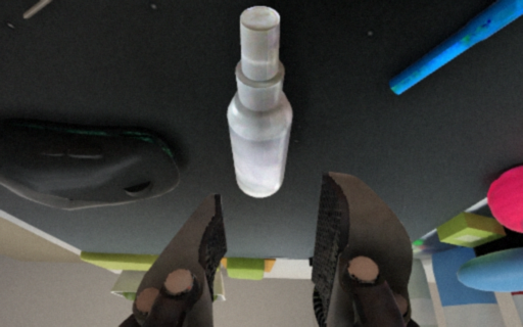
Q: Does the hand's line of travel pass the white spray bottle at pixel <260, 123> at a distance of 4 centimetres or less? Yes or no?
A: Yes.
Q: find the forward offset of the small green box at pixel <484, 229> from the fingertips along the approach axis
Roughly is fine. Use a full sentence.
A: Along the gripper's pointing direction, the small green box at pixel <484, 229> lies ahead of the fingertips by 10 centimetres.
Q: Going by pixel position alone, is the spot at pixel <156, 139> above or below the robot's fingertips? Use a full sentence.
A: The spot at pixel <156, 139> appears above the robot's fingertips in the frame.
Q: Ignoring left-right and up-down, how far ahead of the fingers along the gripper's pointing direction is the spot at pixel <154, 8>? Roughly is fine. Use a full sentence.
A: The fingertips would come level with the spot at pixel <154, 8> after a forward move of 3 centimetres.
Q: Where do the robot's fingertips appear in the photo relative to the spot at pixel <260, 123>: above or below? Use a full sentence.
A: In the photo, the robot's fingertips are below the spot at pixel <260, 123>.
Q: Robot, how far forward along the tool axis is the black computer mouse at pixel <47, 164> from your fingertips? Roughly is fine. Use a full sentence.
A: Counting only the direction the gripper points, the black computer mouse at pixel <47, 164> is ahead of the jaw tips by 3 centimetres.
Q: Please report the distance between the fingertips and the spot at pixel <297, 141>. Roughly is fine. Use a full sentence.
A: The distance from the fingertips to the spot at pixel <297, 141> is 6 centimetres.
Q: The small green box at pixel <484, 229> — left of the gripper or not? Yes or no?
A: No.
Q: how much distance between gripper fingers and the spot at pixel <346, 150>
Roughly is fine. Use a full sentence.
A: The spot at pixel <346, 150> is located 8 centimetres from the end effector's fingertips.
